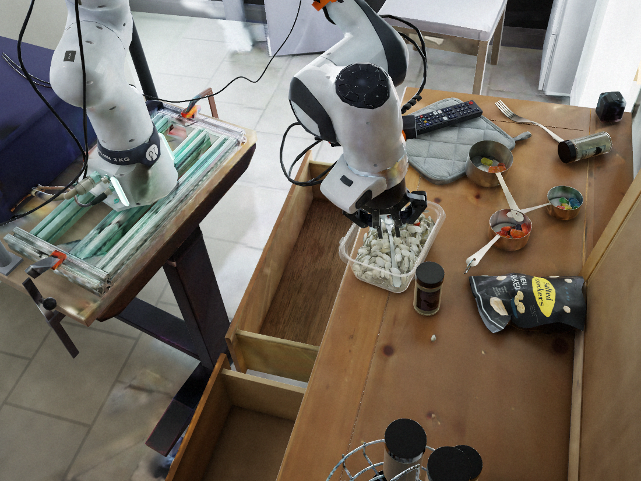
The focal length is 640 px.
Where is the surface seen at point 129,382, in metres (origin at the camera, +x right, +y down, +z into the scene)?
(-0.594, 0.441, 2.002)

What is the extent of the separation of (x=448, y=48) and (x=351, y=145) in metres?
1.80

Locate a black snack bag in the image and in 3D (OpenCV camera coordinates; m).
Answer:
[544, 299], at (0.346, 0.092, 1.005)

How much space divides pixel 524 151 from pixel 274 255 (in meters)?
0.56

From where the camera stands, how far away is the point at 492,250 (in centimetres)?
114.4

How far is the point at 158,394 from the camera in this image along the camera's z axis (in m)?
1.97

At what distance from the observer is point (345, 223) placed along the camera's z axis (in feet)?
5.07

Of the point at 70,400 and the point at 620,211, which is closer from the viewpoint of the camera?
the point at 620,211

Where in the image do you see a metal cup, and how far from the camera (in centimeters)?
[500, 216], 116.9 centimeters

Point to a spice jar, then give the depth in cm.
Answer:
(601, 143), 124.9 cm

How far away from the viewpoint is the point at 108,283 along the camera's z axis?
1272 mm

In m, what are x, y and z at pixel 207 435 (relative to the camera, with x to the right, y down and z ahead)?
(-0.201, 0.344, 1.144)

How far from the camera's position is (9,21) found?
82.11 inches

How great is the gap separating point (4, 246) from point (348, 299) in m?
0.78

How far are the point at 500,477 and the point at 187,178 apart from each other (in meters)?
0.88

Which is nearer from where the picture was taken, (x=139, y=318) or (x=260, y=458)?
(x=260, y=458)

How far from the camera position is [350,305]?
1.08 metres

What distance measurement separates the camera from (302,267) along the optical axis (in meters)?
1.47

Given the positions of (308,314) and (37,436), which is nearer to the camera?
(308,314)

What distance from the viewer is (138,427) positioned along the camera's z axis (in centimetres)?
190.3
